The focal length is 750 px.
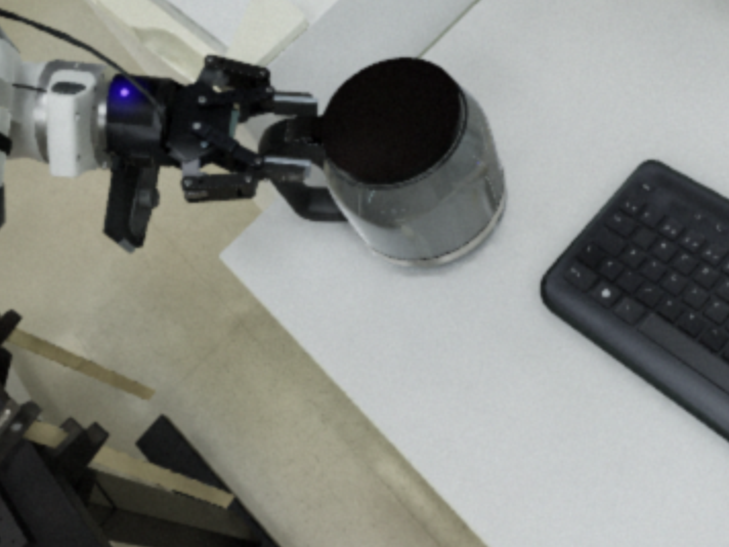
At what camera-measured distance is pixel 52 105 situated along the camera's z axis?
534 millimetres

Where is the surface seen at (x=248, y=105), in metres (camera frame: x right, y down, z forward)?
(-0.100, -0.144, 0.634)

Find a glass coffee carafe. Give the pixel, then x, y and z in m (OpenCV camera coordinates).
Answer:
(414, 212), at (0.039, -0.050, 0.606)

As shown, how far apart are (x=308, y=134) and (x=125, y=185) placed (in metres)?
0.175

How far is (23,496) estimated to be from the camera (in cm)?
66.1

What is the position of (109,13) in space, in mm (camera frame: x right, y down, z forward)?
(-294, -300, 843)

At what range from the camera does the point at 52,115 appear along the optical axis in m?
0.536

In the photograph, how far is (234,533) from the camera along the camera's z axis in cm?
123.4

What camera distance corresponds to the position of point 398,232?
2.064 feet

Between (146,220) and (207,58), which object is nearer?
(207,58)

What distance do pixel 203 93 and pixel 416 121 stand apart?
0.186 m

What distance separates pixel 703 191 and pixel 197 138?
42.2 cm

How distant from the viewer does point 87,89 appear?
1.849 feet

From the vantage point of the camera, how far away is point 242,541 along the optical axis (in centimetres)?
125.1

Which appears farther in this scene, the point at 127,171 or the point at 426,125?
the point at 127,171

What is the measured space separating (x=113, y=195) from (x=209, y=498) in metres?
0.486

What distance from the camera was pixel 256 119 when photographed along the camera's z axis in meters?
0.748

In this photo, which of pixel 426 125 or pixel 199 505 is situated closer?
pixel 426 125
